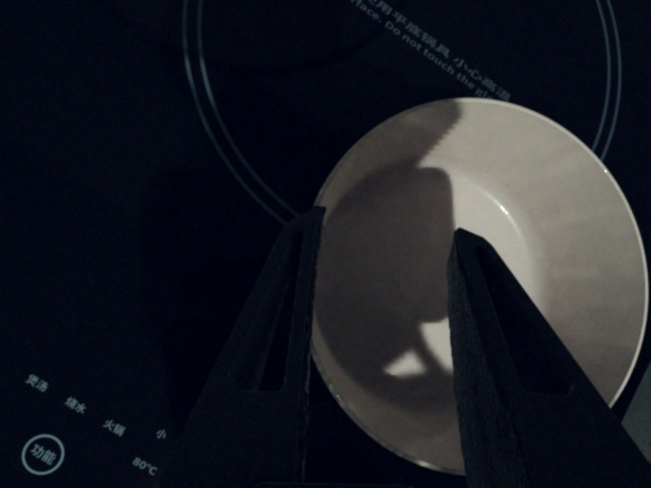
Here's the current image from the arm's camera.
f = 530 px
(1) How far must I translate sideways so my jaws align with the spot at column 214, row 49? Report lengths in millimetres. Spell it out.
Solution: left fifty-five millimetres
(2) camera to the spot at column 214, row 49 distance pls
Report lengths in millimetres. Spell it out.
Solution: two hundred one millimetres
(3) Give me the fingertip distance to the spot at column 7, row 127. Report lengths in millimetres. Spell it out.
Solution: one hundred forty-four millimetres
